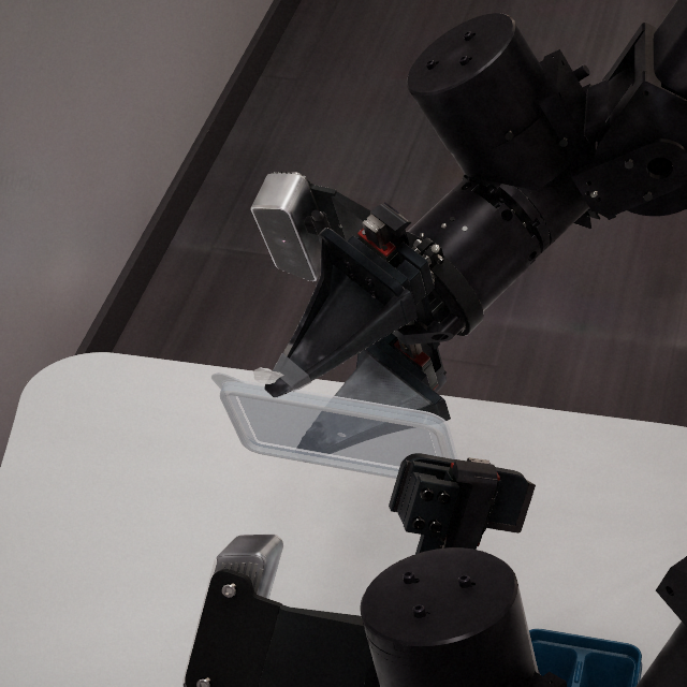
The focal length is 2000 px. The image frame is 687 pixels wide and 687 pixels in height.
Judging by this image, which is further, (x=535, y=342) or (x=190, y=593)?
(x=535, y=342)

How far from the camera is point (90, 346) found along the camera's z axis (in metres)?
2.209

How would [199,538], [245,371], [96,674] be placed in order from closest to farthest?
[96,674]
[199,538]
[245,371]

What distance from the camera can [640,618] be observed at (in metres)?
1.110

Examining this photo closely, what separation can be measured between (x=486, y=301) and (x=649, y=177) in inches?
4.02

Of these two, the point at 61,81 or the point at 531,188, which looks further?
the point at 61,81

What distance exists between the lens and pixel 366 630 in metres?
0.710

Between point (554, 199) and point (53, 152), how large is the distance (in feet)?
3.615

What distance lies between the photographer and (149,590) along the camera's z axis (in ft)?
3.707

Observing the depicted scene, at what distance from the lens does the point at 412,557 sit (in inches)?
29.11

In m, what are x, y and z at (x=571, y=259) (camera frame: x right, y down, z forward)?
(0.276, -0.102, 2.418)

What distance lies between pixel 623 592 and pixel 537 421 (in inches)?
5.92

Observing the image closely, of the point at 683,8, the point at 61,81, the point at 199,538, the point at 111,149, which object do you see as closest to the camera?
the point at 683,8

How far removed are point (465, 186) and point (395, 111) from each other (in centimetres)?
167.3

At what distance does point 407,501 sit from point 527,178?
246 millimetres

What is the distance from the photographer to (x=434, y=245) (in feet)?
3.223

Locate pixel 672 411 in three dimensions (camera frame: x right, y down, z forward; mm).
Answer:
(362, 75, 2200)

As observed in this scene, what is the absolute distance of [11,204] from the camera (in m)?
1.940

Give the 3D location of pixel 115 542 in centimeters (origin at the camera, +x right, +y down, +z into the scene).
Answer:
(-13.2, 11.6, 116.0)

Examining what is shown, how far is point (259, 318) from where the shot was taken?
233.3cm

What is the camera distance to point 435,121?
39.32 inches

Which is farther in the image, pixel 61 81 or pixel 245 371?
pixel 61 81

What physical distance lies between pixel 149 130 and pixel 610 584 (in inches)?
51.84
